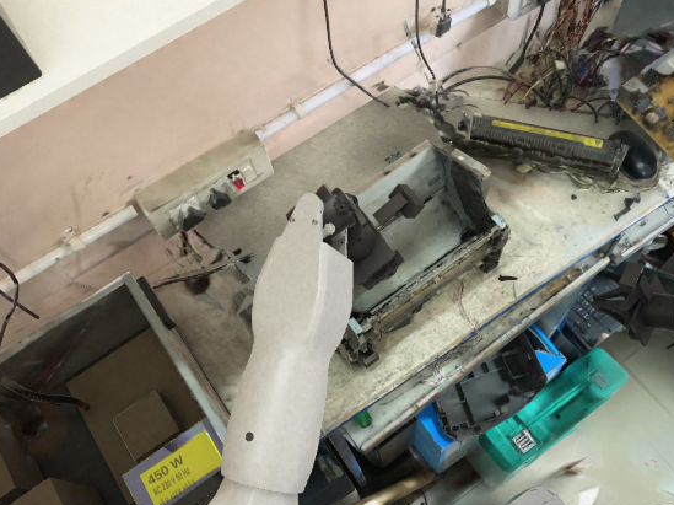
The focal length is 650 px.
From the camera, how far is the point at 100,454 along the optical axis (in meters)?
1.023

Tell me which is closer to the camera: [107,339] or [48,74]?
[48,74]

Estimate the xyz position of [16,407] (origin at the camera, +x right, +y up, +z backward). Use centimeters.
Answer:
(-52.5, -25.4, -105.5)

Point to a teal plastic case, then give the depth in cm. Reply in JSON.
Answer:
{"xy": [513, 449], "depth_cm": 149.4}

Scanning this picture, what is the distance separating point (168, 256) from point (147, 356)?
19.0cm

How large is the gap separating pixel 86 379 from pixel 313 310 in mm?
547

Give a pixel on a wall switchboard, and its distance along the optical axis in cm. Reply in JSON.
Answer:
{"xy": [168, 199], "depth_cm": 106.3}

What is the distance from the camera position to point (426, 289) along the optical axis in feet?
3.217

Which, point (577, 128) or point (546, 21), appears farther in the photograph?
point (546, 21)

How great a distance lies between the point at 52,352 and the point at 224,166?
39.8cm

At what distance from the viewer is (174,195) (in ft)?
3.494

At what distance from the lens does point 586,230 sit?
1118 mm

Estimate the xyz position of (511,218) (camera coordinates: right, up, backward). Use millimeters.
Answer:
(303, 60, -1140)

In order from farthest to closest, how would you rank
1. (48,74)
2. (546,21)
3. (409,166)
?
(546,21) → (409,166) → (48,74)

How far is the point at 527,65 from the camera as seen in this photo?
50.27 inches

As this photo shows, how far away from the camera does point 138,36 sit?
2.013 ft

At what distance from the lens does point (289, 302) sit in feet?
2.390

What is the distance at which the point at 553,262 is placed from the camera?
1.098 meters

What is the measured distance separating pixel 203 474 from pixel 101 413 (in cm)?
29.6
